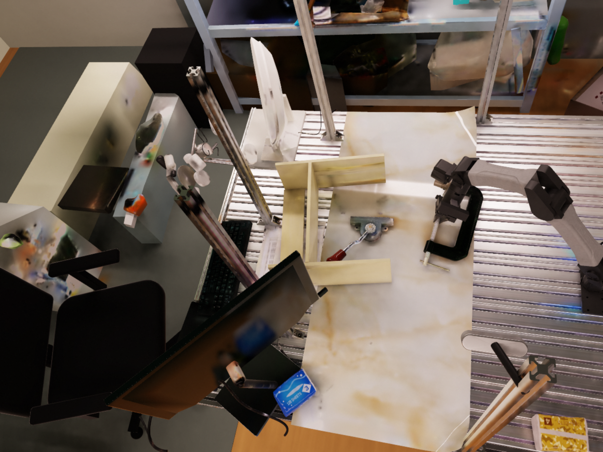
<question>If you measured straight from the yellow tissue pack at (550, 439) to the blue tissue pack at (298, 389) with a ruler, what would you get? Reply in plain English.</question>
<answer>I'd say 0.68 m.</answer>
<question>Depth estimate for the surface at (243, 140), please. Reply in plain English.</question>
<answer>I'd estimate 1.98 m.</answer>
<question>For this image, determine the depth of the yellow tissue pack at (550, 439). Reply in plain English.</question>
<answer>I'd estimate 1.24 m.</answer>
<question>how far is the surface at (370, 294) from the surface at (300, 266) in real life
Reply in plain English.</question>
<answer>I'd say 0.48 m.</answer>
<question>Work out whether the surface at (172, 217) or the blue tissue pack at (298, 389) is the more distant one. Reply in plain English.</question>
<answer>The surface at (172, 217), by depth.</answer>
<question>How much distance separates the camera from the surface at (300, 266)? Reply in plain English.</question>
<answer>1.17 m, roughly.</answer>
